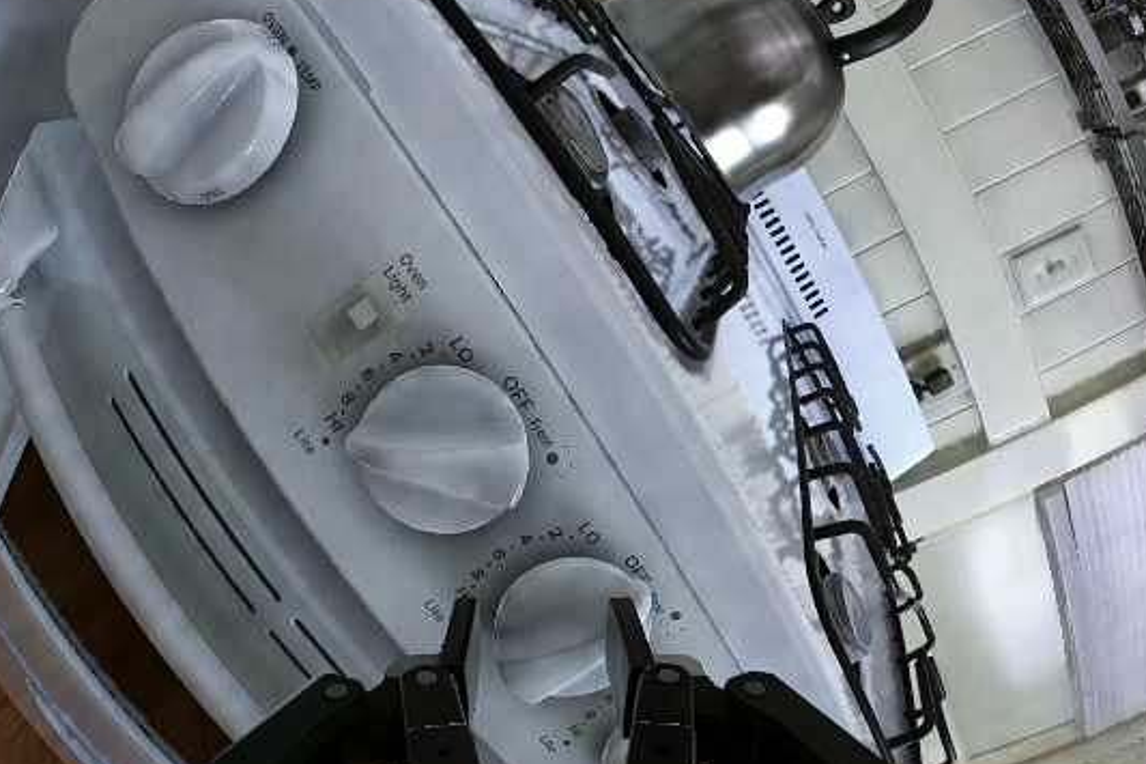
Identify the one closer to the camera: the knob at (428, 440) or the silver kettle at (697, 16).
The knob
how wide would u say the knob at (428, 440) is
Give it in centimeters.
5.1cm
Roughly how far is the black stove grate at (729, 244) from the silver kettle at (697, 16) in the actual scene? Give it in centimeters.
21.4cm
